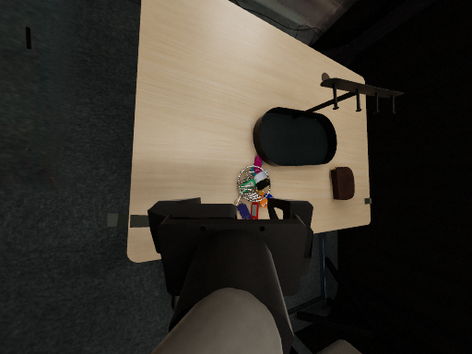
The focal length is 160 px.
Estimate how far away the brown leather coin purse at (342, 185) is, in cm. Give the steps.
True span ≈ 10.7 cm
Edge pixels: (342, 167), (342, 200)
Span in pixels = 200 − 167 = 33 px
Distance = focal length × true span ÷ span in pixels = 160 × 10.7 ÷ 33 = 51.9 cm
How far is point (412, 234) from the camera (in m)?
1.150
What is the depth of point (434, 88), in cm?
111.0
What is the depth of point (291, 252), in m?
0.111
